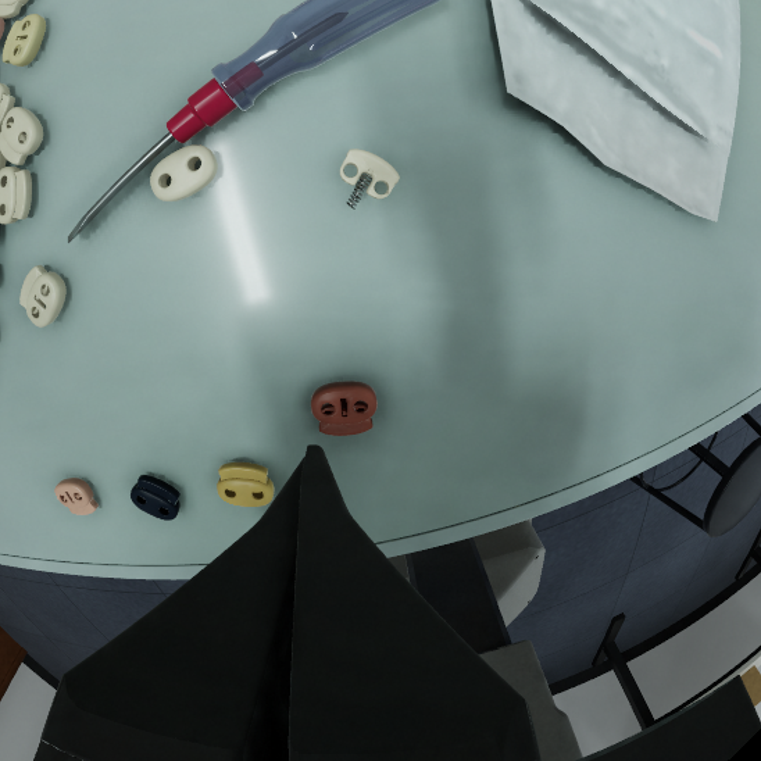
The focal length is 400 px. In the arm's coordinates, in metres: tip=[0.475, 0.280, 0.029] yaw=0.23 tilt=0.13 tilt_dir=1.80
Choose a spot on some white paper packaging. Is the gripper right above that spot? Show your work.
White paper packaging: pixel (613, 34)
Where the gripper would land: (318, 412)
Offset right in the image ~ 0.090 m
Offset up in the image ~ 0.124 m
Image right, in the arm's axes = (cos(yaw), sin(yaw)) = (cos(0.23), sin(0.23)) = (0.974, 0.228)
Image up, in the arm's axes = (-sin(yaw), cos(yaw)) = (-0.228, 0.974)
Move = offset right * image right + offset up * image up = 0.090 * (0.974, 0.228) + 0.124 * (-0.228, 0.974) = (0.059, 0.141) m
New position = tip + move = (0.475, 0.280) + (0.059, 0.141) = (0.534, 0.421) m
Length of the move = sqrt(0.059**2 + 0.141**2) = 0.153 m
Lined up (within 0.02 m)? 0.153 >= 0.02, so no
